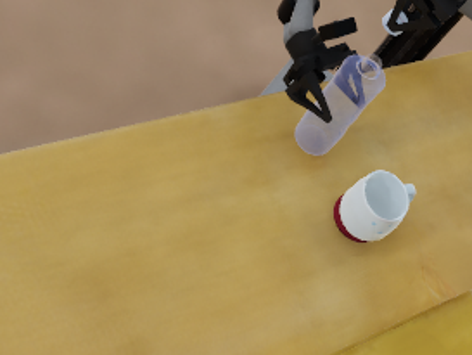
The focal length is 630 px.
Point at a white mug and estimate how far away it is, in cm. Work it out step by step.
Pixel: (363, 200)
Edge pixels: (349, 232), (400, 180)
Apparent size = sqrt((400 - 349)^2 + (232 - 180)^2) = 73 px
Real size ≈ 11.4 cm
Distance from the camera = focal length * real size / apparent size = 630 * 11.4 / 73 = 98.4 cm
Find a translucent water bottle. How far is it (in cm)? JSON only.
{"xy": [343, 101], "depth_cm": 93.2}
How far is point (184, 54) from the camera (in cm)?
202.5
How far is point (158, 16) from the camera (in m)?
2.059
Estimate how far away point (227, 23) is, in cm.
214.5
